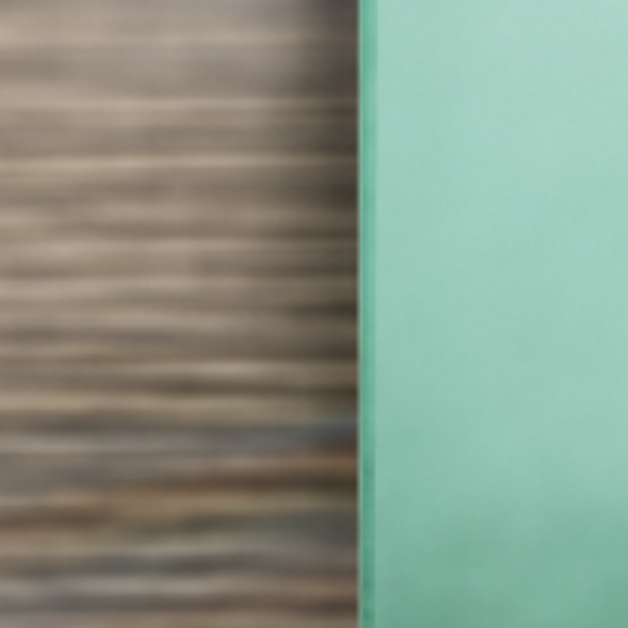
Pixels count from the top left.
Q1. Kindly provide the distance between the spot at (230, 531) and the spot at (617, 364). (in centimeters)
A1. 4.9 centimeters.

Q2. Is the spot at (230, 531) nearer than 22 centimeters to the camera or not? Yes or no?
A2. Yes.

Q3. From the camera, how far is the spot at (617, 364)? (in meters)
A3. 0.099 meters.

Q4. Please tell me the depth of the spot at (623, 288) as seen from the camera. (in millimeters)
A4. 97 millimeters.

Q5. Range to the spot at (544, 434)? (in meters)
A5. 0.101 meters.

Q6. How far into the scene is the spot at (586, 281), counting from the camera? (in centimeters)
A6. 9.7 centimeters.

